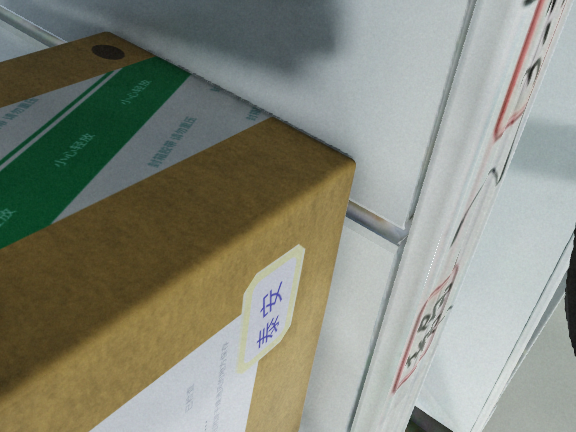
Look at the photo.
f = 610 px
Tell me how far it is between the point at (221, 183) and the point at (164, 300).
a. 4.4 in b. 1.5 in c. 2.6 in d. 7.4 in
b. 1.5 in
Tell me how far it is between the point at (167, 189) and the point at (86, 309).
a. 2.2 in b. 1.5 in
b. 1.5 in
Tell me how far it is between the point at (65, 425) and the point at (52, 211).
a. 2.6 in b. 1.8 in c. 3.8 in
b. 1.8 in
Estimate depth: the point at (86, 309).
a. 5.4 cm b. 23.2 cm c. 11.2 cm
c. 11.2 cm
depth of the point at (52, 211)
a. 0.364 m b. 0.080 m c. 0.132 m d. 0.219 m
c. 0.132 m
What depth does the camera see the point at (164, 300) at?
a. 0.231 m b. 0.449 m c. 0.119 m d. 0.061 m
c. 0.119 m
